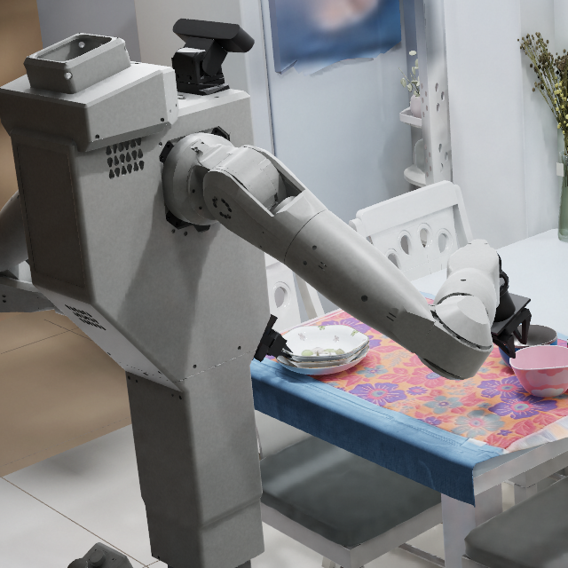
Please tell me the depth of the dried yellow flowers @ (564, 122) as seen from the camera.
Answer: 383cm
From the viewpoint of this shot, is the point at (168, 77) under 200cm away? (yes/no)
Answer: no
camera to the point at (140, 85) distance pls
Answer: 247cm
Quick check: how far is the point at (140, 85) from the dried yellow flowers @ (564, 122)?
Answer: 164cm
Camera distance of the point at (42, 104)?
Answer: 250cm
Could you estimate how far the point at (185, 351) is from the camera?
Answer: 270cm
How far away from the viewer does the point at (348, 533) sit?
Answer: 326cm
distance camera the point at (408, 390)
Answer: 314cm
